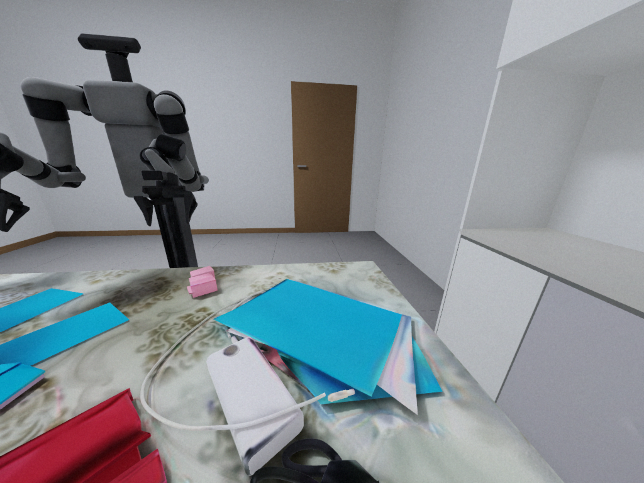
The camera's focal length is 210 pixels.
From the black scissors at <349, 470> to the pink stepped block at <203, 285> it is 446 mm.
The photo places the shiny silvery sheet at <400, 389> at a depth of 286 mm.
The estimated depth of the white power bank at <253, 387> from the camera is 269 mm.
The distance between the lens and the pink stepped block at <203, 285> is 508 mm.
